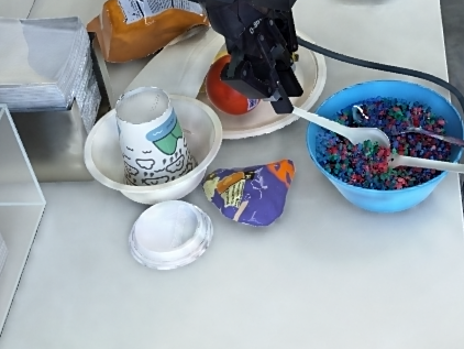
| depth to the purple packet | 99.1 cm |
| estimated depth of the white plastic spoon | 101.0 cm |
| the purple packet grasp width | 8.6 cm |
